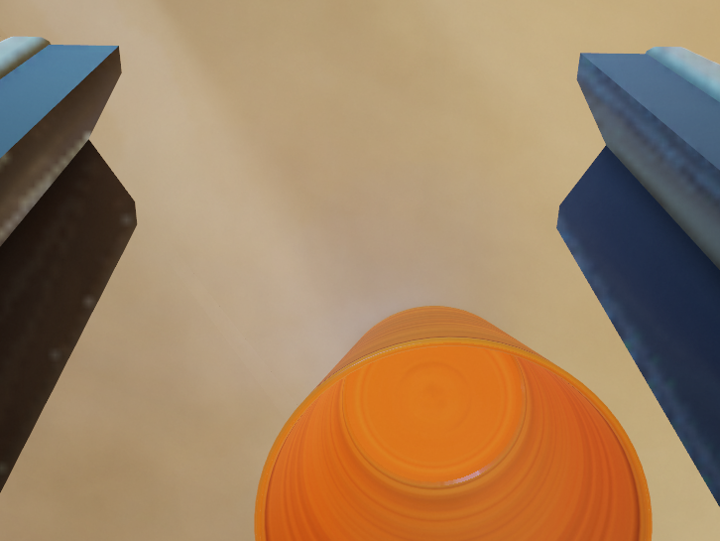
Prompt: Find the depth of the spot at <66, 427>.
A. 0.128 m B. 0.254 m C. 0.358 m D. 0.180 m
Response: B

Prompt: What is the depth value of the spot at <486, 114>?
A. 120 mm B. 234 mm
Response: B

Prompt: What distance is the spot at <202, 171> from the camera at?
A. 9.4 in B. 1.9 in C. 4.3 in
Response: A

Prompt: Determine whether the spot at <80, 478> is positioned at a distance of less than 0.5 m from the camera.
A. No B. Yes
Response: B

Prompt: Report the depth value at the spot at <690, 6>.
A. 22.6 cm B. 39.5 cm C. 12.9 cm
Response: A

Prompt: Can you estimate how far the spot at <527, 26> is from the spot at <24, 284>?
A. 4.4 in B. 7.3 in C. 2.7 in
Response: B

